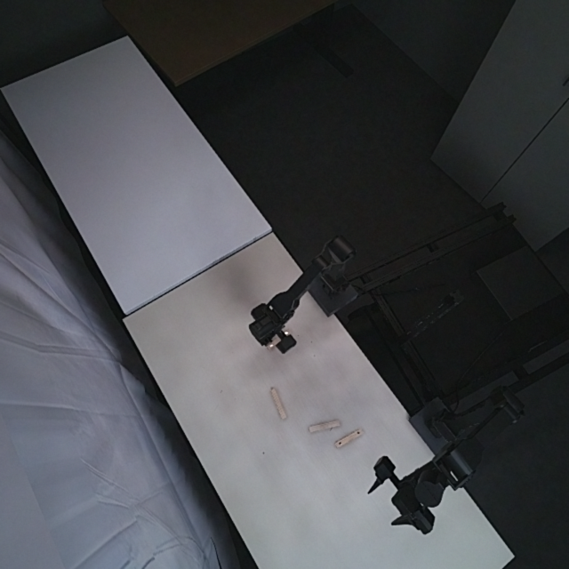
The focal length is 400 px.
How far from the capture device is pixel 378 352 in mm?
2097

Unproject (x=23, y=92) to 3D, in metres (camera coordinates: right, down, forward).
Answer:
(-1.268, -0.935, 1.954)

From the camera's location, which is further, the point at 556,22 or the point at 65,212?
the point at 65,212

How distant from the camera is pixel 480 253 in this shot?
1.715 meters

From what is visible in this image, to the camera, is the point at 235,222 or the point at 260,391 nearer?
the point at 260,391

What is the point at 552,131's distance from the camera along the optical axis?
196.0 centimetres

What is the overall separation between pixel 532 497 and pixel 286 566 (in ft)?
4.830

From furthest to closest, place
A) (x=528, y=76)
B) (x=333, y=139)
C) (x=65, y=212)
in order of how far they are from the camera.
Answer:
(x=333, y=139), (x=65, y=212), (x=528, y=76)

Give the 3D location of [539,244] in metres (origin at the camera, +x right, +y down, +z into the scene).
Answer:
(1.532, -0.243, 2.418)

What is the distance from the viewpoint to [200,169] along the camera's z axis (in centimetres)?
180.7

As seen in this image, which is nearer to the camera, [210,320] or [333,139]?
[210,320]

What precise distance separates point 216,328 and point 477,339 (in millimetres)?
1022

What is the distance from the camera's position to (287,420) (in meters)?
1.431

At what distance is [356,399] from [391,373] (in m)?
0.662

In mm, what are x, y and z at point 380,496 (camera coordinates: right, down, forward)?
(324, 711, 1348)

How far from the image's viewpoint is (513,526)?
198.1cm

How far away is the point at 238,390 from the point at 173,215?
0.788 meters

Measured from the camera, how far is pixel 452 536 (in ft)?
4.297

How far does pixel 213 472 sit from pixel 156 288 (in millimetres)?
715

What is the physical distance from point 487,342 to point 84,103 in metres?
2.105

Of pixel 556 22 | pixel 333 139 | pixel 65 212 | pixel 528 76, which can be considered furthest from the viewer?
pixel 333 139

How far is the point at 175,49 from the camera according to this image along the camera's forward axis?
212.1 cm

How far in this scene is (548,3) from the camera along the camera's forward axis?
166.4 cm
